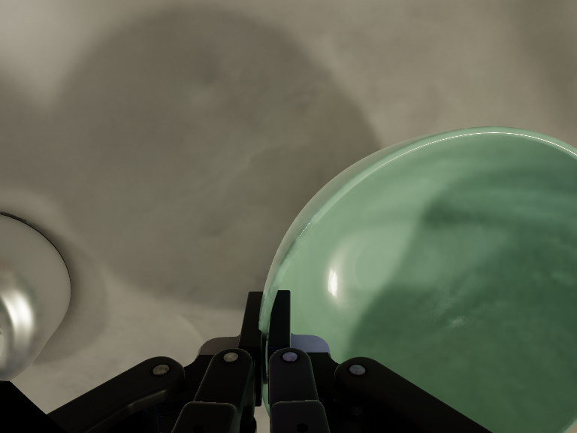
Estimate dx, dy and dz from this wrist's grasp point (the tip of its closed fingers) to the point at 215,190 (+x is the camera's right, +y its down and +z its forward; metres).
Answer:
(-0.032, -0.055, 0.059)

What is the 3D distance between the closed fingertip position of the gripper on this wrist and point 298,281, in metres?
0.037

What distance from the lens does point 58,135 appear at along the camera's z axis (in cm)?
19.4

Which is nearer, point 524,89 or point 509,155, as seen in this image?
point 509,155

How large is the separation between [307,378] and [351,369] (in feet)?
0.040

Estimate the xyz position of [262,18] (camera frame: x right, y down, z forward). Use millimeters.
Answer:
(-13, -99, 195)

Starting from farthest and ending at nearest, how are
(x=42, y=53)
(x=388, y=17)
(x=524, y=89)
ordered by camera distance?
(x=524, y=89), (x=388, y=17), (x=42, y=53)

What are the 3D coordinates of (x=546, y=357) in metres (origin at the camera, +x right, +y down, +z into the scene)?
(0.120, 0.066, 0.183)

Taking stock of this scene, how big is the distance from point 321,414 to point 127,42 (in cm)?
18.4

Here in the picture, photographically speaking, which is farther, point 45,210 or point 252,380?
point 45,210

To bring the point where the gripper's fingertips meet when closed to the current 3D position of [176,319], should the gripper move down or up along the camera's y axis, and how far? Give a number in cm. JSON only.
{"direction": "down", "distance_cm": 2.0}

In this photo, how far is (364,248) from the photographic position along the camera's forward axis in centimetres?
20.4

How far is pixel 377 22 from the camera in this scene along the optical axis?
20.5 cm

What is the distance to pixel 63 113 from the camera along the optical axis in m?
0.192

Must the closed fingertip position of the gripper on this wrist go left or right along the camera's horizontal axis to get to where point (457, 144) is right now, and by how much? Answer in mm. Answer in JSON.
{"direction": "right", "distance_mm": 74}

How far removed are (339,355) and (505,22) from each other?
0.202m

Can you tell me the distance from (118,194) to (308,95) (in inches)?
4.47

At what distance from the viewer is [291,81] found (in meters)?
0.206

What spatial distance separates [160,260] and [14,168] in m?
0.084

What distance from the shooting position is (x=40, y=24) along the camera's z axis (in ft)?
0.592

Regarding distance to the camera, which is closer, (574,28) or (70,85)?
(70,85)

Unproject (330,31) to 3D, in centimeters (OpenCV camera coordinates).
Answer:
(2.2, -9.5, 20.2)

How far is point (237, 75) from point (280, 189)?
6.4cm

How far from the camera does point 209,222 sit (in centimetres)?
21.9

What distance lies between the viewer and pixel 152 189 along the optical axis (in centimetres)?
20.9

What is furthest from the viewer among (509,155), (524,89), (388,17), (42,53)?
(524,89)

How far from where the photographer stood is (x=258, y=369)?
12.0cm
